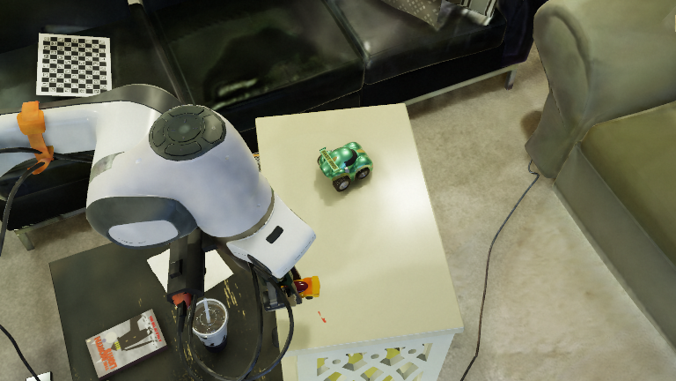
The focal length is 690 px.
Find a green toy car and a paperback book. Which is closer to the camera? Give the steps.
Green toy car: at (341, 169), depth ~ 105.9 cm
Paperback book: at (110, 356), depth ~ 167.8 cm
Depths: 105.9 < 167.8
Closer to the camera: green toy car
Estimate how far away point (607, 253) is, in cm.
225.8
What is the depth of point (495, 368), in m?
2.108
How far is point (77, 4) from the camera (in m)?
2.277
